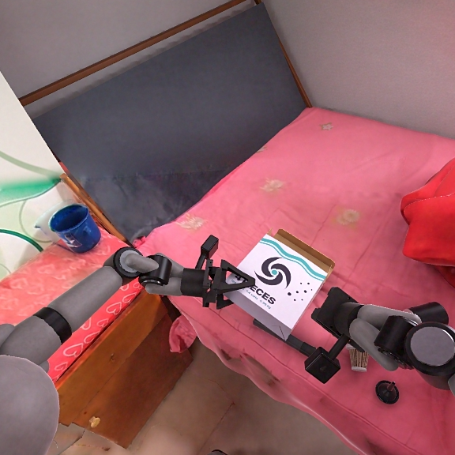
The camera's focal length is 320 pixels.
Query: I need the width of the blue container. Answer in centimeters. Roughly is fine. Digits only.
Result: 9
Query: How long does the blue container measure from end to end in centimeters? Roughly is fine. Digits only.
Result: 12
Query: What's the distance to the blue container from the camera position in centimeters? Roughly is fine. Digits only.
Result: 78
